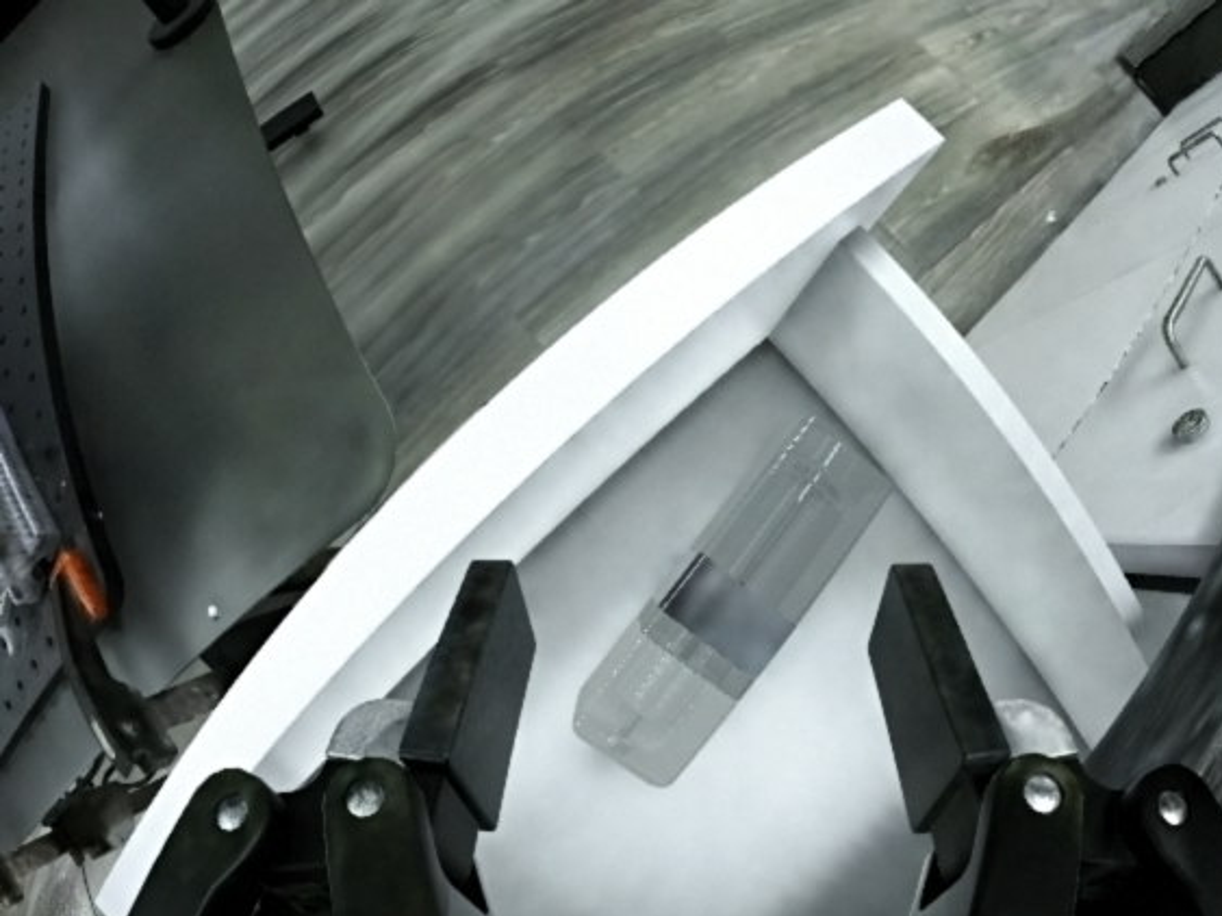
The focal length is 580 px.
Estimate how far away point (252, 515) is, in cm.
18.6
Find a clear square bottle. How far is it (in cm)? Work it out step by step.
Location: (730, 602)
Edges: (684, 664), (848, 445)
Apparent size = √((848 − 684)² + (664 − 445)²) = 274 px
Real size ≈ 10.4 cm
Depth = focal length × real size ÷ apparent size = 580 × 10.4 ÷ 274 = 22.0 cm
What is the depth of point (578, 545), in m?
0.254
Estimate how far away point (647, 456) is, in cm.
25.8
